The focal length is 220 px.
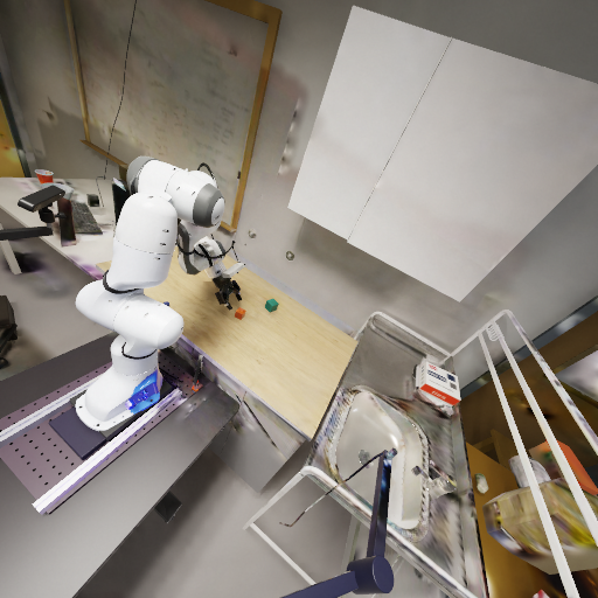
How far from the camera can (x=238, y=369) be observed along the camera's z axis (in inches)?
35.52

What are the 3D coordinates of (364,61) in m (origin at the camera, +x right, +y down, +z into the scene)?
(0.254, -0.914, 0.864)

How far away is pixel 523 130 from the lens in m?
0.761

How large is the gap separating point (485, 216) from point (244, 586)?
198.1cm

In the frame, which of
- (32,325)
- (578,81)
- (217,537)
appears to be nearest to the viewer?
(578,81)

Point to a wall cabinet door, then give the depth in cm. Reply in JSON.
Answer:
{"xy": [376, 77], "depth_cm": 86.8}

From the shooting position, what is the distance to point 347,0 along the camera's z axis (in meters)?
1.037

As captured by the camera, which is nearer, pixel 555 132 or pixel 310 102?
pixel 555 132

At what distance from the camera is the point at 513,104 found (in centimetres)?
74.9

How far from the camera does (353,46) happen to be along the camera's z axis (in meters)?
0.861

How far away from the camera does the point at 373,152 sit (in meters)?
0.971

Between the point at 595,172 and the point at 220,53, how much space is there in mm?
1991

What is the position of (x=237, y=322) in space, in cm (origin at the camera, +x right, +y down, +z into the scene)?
(-29.8, 11.7, 109.3)

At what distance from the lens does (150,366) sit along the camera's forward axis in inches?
26.25

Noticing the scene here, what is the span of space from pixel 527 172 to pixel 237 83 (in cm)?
158.0

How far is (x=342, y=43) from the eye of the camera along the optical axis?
0.871 metres

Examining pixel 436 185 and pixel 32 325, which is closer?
pixel 436 185

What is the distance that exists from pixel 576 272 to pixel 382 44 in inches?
52.02
